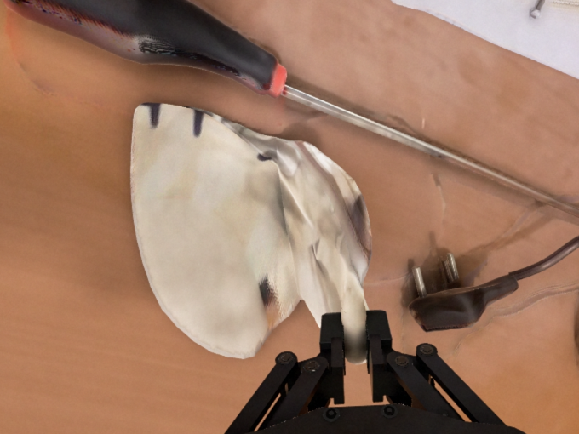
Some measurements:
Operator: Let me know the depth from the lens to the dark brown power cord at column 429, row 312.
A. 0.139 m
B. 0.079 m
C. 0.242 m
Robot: C
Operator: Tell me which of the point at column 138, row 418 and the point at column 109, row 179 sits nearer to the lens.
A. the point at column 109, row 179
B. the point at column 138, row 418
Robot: A
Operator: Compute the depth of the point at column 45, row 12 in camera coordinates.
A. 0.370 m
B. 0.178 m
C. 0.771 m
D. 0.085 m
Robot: B
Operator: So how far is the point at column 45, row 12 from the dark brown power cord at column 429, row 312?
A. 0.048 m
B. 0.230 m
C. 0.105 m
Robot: B
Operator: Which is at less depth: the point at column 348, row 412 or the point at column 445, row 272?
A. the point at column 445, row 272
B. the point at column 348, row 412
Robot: B
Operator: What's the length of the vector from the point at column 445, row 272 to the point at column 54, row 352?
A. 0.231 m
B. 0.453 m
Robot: A
